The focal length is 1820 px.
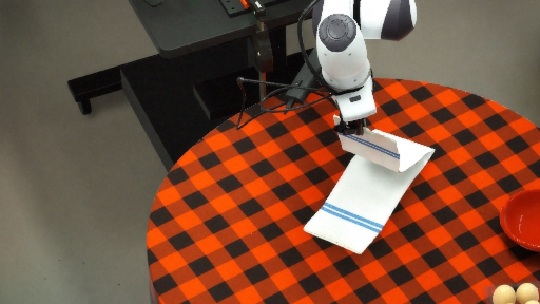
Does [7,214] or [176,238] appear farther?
[7,214]

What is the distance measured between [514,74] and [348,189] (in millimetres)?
1492

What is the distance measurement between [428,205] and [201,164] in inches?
19.01

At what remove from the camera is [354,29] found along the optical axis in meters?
3.224

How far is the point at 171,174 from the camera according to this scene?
3.779m

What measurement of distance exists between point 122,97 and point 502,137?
5.035 feet

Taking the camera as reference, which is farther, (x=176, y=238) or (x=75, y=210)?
(x=75, y=210)

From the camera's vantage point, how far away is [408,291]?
352.8 cm

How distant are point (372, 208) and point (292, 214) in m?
0.163

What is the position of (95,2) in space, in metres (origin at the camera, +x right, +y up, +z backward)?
(-0.514, 0.440, -5.368)

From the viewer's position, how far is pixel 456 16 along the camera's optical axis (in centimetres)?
528.0

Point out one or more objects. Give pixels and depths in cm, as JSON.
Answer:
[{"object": "white towel", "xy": [370, 210], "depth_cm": 368.0}]

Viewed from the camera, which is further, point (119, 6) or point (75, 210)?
point (119, 6)

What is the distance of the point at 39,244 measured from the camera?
15.323 ft

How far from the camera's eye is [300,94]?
3376mm

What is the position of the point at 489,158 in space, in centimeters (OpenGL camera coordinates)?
(45.7, -1.4, -378.2)

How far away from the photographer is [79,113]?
5.023m

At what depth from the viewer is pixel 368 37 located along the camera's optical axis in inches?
130.47
